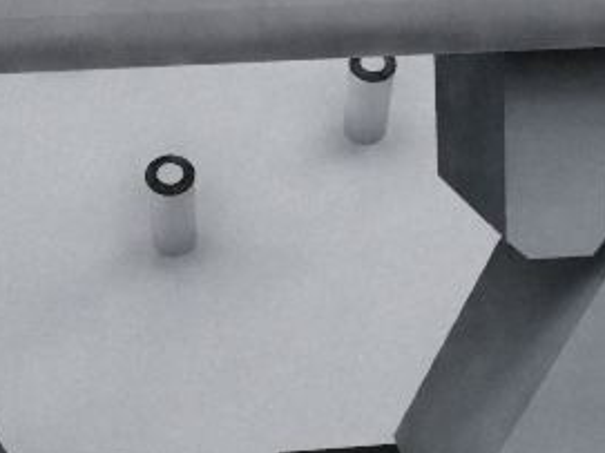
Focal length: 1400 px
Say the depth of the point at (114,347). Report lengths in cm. 21.3 centimetres
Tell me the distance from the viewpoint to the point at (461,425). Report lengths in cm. 8.6 centimetres
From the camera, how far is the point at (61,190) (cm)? 22.9 centimetres
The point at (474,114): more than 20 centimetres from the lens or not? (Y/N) N
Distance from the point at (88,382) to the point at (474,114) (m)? 0.138 metres
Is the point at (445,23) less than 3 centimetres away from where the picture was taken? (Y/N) N
